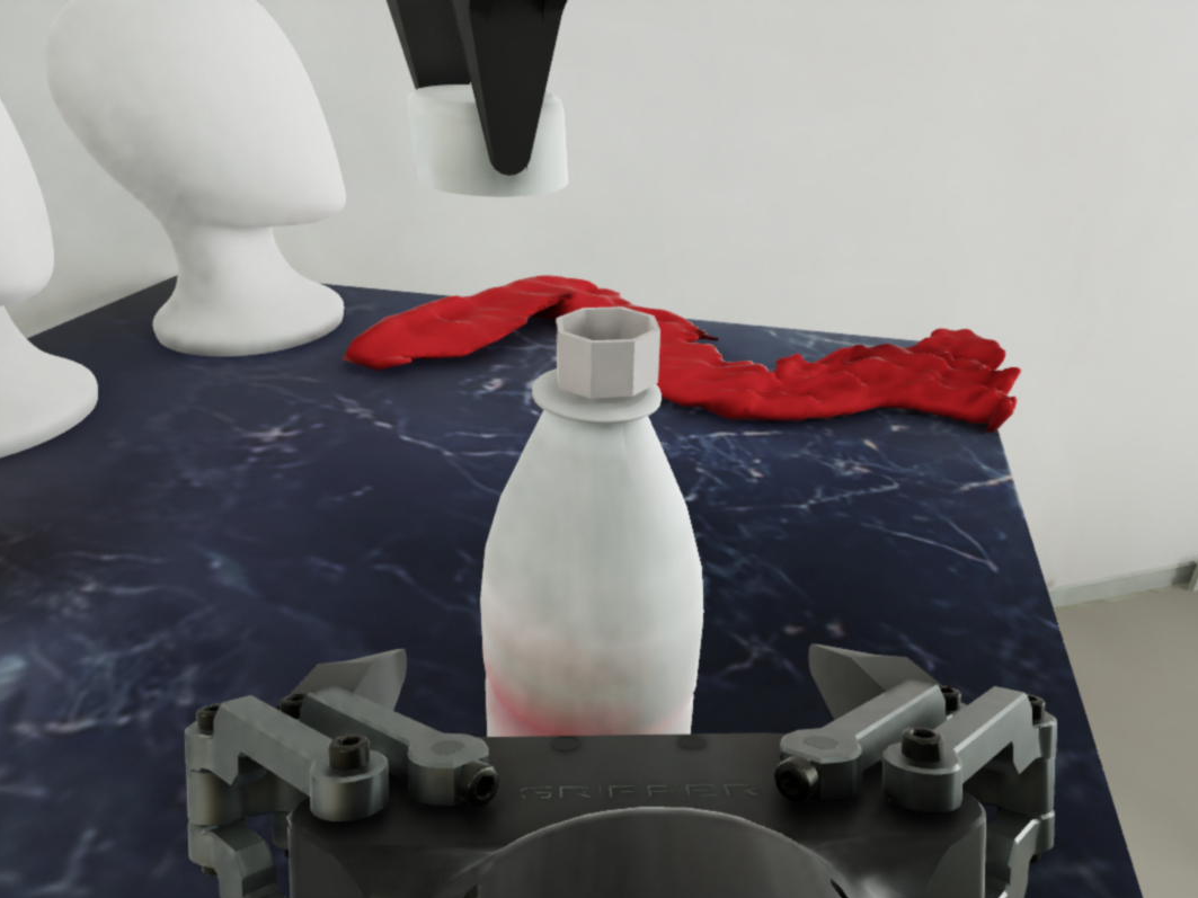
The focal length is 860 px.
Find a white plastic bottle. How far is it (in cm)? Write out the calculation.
Location: (602, 500)
Edge pixels: (492, 522), (689, 519)
Size in the image = √((689 − 492)² + (522 − 519)²) = 197 px
True size ≈ 5.4 cm
Distance from the camera = focal length × true size ÷ size in the image = 860 × 5.4 ÷ 197 = 23.6 cm
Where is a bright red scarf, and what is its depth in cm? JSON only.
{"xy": [937, 375], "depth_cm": 63.3}
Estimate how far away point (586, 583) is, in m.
0.216
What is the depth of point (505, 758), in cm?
13.1
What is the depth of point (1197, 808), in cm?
120.8
